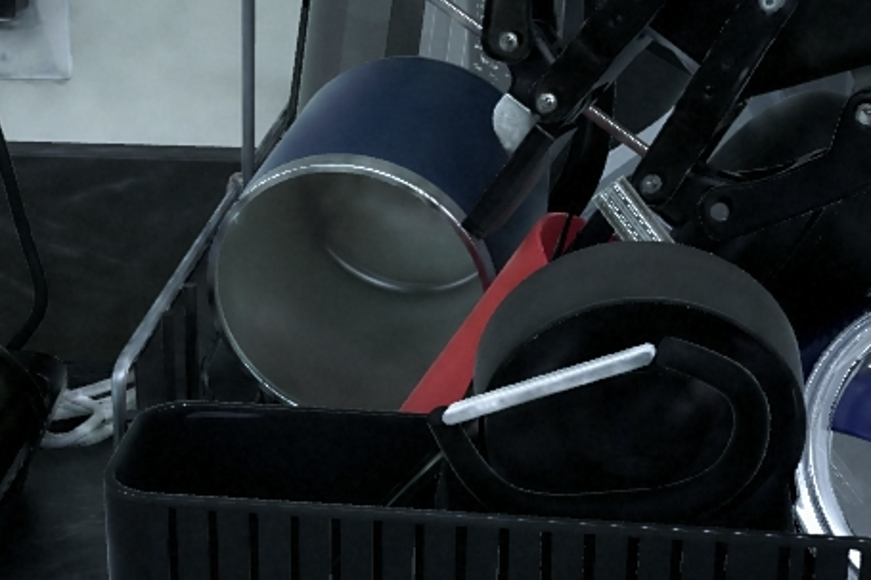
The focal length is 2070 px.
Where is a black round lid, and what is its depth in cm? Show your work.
Pixel: (558, 402)
Edges: (473, 371), (803, 391)
Apparent span = √((803 - 473)² + (391 - 371)²) = 331 px
Real span ≈ 7.8 cm
Distance from the camera = focal length × real span / apparent span = 2070 × 7.8 / 331 = 48.8 cm
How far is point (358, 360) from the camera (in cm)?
66.6
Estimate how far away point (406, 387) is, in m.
0.647
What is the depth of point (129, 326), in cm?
99.5
